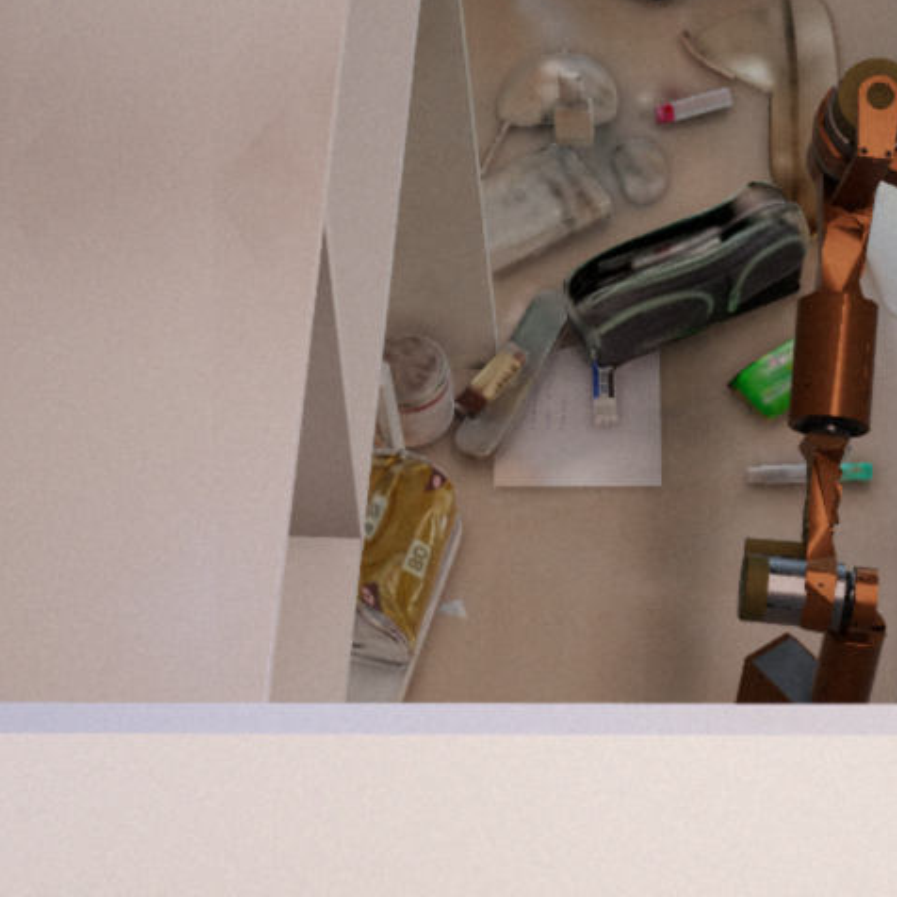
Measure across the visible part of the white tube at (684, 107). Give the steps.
Real size ~ 6.9 cm
Edges: (655, 116), (730, 95)
Apparent size = sqrt((730 - 655)**2 + (116 - 95)**2) = 78 px
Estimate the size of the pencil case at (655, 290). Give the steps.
Real size ~ 21.6 cm
Edges: (573, 329), (806, 220)
Apparent size = sqrt((806 - 573)**2 + (329 - 220)**2) = 257 px
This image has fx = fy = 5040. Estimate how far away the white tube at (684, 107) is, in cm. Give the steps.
Depth = focal length * real size / apparent size = 5040 * 6.9 / 78 = 445.8 cm
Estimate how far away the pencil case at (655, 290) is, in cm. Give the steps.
Depth = focal length * real size / apparent size = 5040 * 21.6 / 257 = 423.6 cm
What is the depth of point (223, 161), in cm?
312.5
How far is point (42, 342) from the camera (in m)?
3.054
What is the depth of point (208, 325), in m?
3.053
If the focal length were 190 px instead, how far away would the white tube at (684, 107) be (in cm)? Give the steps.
Depth = focal length * real size / apparent size = 190 * 6.9 / 78 = 16.8 cm
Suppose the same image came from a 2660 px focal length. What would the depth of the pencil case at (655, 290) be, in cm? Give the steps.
Depth = focal length * real size / apparent size = 2660 * 21.6 / 257 = 223.6 cm
